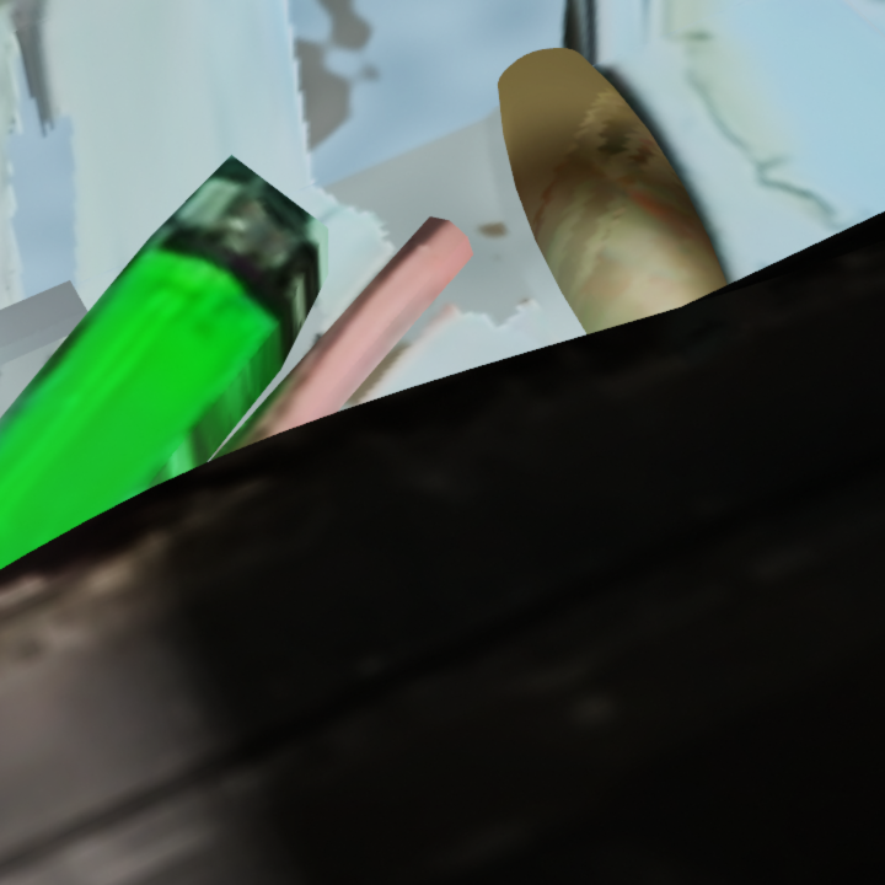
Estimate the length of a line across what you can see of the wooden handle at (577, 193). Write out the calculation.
Physical size ≈ 2.1 cm
Opposite edges: (527, 219), (662, 151)
Apparent size = √((662 - 527)² + (219 - 151)²) = 151 px
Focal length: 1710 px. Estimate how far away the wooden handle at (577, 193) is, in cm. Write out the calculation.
Depth = focal length × physical size / apparent size = 1710 × 2.1 / 151 = 23.8 cm
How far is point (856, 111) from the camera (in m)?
0.265
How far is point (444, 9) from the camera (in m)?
0.243
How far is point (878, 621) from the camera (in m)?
0.115
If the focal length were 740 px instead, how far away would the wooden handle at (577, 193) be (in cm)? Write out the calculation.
Depth = focal length × physical size / apparent size = 740 × 2.1 / 151 = 10.3 cm
